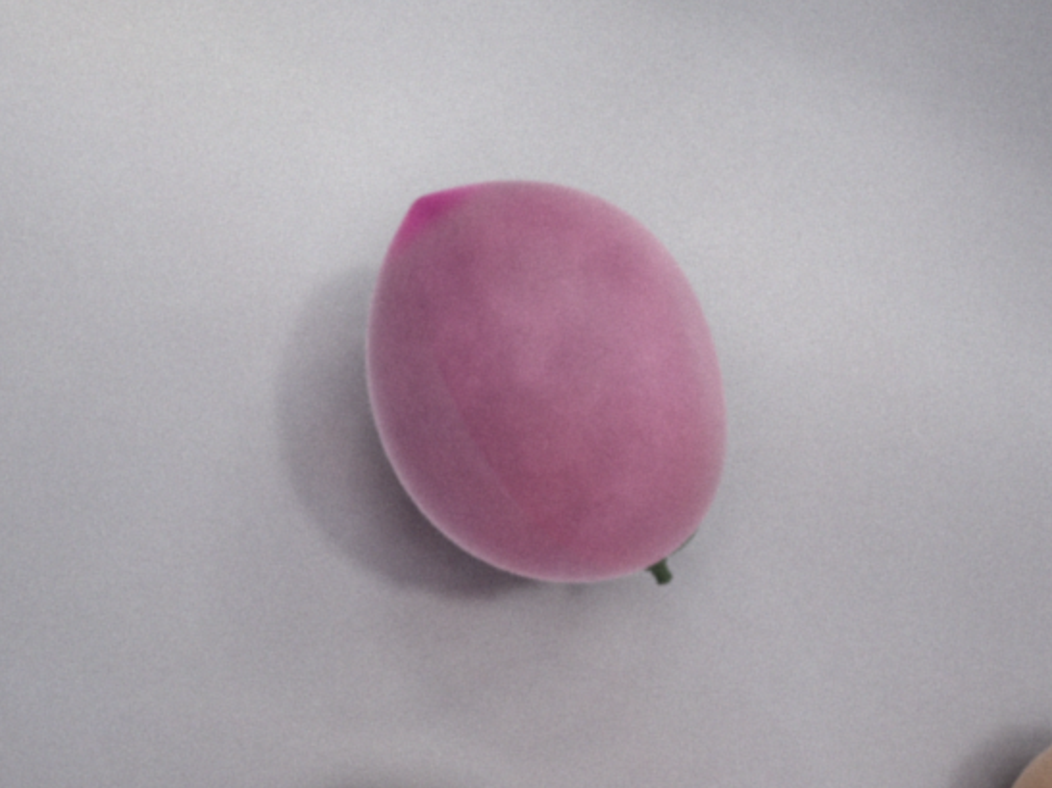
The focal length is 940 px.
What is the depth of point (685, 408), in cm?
13.2
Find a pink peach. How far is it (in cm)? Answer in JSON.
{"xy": [551, 360], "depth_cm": 12.2}
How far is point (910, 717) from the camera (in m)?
0.190
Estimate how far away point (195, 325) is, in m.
0.170
